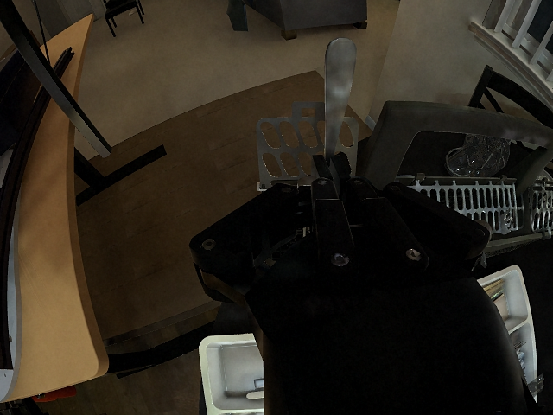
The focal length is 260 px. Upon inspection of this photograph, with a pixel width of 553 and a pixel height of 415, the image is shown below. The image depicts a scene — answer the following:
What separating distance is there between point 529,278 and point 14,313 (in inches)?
32.02

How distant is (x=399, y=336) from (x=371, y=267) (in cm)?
4.6

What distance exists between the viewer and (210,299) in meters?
1.023

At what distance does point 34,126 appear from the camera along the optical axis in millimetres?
299

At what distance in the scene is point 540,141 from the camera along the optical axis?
0.161 meters

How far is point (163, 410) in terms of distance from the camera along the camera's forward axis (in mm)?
803

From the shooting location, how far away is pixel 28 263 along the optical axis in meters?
0.212

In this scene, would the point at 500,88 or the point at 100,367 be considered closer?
the point at 100,367

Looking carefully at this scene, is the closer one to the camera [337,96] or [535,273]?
[337,96]

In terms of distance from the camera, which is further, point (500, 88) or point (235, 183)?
point (235, 183)

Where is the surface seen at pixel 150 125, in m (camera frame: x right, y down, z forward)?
(-0.820, -0.533, 1.484)

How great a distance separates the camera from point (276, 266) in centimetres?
8.5

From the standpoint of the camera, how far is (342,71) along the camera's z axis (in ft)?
0.380

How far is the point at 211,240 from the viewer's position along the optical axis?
0.089 meters

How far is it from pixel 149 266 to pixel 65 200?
0.949 meters

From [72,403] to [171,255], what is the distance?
1062 millimetres

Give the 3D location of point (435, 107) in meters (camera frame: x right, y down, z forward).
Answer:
(0.117, -0.074, 0.155)
